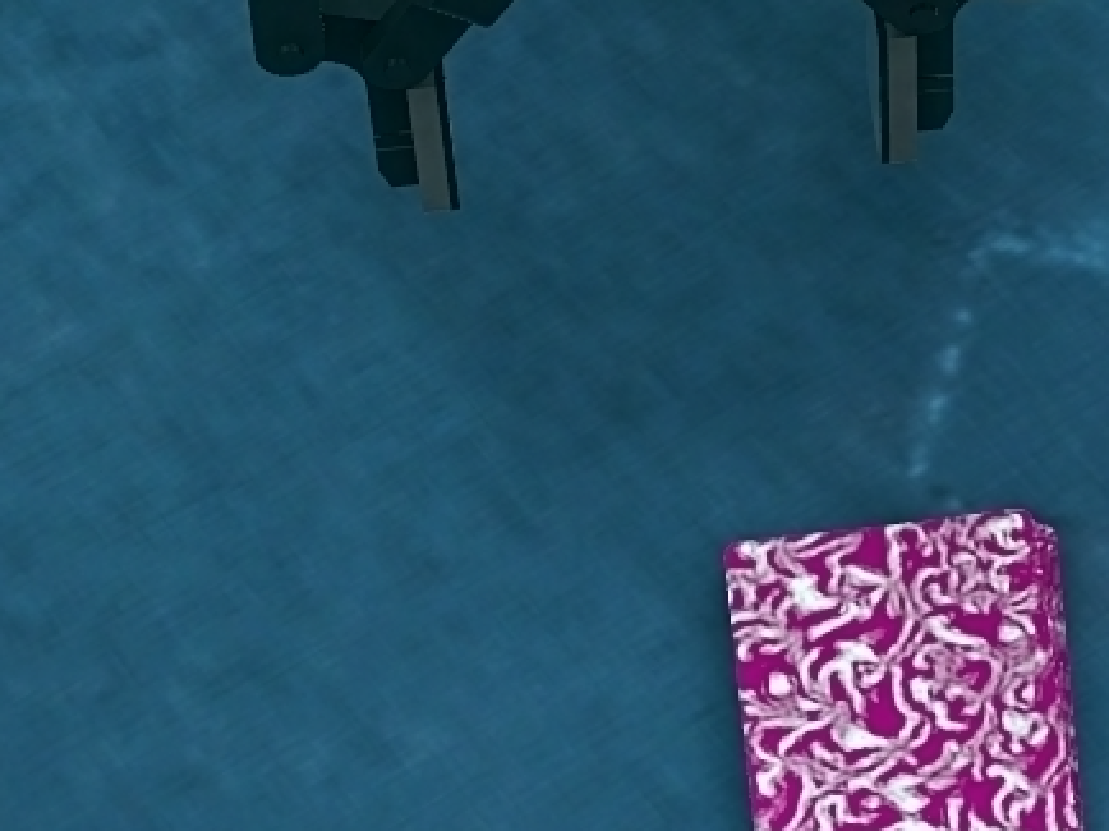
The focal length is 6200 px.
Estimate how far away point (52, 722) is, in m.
1.125
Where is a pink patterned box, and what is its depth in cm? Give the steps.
Location: (847, 655)
Edges: (746, 748), (1059, 713)
Size in pixels = sqrt((1059 - 746)^2 + (748 - 713)^2) = 315 px
Actual size: about 5.7 cm
Depth = focal length * actual size / size in pixels = 6200 * 5.7 / 315 = 112.2 cm
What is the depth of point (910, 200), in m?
1.182
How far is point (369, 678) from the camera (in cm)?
112.8
